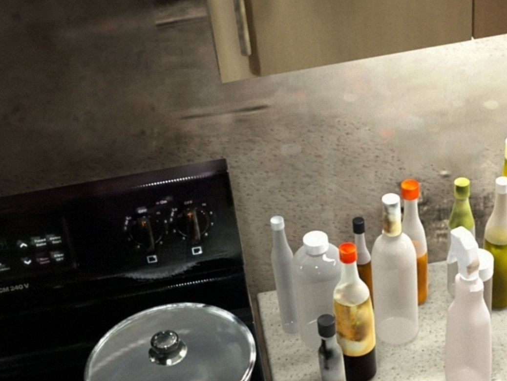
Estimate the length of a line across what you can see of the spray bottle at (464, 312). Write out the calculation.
Real size ~ 6.2 cm
Edges: (447, 312), (488, 312)
Size in pixels = 488 - 447 = 41 px
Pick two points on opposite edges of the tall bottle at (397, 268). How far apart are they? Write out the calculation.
Real size ~ 7.2 cm
Edges: (371, 270), (416, 268)
Size in pixels = sqrt((416 - 371)**2 + (270 - 268)**2) = 45 px
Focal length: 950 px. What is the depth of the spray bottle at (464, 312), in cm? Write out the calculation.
Distance = focal length * real size / size in pixels = 950 * 6.2 / 41 = 143.7 cm
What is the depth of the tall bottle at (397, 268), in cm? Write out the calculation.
Distance = focal length * real size / size in pixels = 950 * 7.2 / 45 = 152.0 cm
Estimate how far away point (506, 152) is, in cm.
155.8
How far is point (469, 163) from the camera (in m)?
1.640
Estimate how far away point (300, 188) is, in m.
1.625
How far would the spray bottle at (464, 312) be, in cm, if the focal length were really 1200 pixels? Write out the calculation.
Distance = focal length * real size / size in pixels = 1200 * 6.2 / 41 = 181.5 cm
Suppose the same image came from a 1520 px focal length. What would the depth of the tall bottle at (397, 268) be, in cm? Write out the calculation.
Distance = focal length * real size / size in pixels = 1520 * 7.2 / 45 = 243.2 cm
